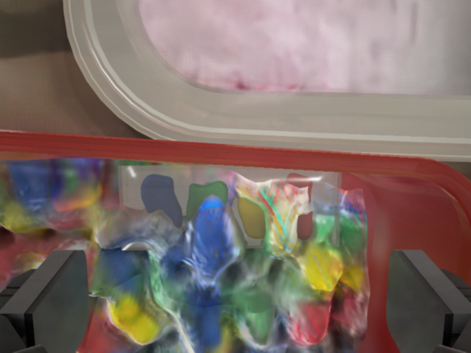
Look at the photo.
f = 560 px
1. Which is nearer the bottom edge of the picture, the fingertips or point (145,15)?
The fingertips are closer to the bottom edge than point (145,15).
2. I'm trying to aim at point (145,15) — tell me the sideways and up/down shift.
The planar move that aligns the end effector with point (145,15) is 3.1 cm left and 6.9 cm up.
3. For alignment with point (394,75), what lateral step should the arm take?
The lateral offset of point (394,75) from the gripper fingertips is 5.4 cm right.
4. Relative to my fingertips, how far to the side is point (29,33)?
The off-center distance of point (29,33) from the gripper centerline is 7.3 cm left.
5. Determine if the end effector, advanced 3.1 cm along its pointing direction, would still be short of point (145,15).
yep
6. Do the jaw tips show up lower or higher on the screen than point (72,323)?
The jaw tips are higher in the image.
